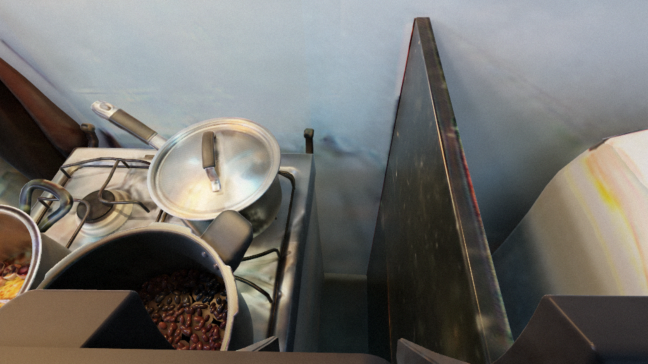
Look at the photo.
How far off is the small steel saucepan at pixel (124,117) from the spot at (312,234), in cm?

Approximately 42.1 centimetres.

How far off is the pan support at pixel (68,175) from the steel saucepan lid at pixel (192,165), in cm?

Approximately 36.2 centimetres.

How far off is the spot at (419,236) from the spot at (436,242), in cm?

Approximately 8.2 centimetres.

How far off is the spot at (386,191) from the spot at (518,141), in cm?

Approximately 29.4 centimetres.

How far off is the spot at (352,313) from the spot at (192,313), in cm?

Approximately 98.9 centimetres.

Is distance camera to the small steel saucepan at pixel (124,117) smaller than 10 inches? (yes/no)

no

